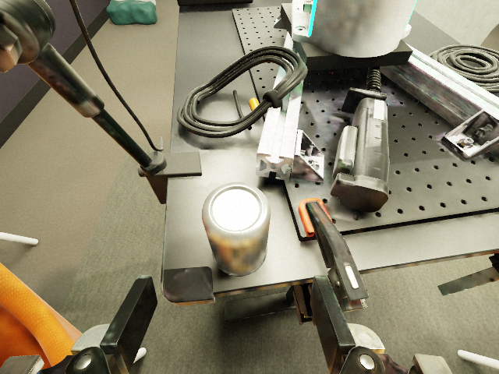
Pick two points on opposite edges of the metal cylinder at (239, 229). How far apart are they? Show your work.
Physical size ≈ 4.8 cm
Edges: (205, 229), (268, 229)
Size in the image = 268 − 205 = 63 px
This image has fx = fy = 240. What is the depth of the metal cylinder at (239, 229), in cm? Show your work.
Distance = focal length × physical size ÷ size in the image = 240 × 4.8 ÷ 63 = 18.3 cm
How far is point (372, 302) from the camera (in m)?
1.049
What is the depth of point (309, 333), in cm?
98.2
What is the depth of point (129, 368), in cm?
10.2
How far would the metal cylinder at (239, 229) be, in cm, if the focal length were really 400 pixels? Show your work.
Distance = focal length × physical size ÷ size in the image = 400 × 4.8 ÷ 63 = 30.5 cm
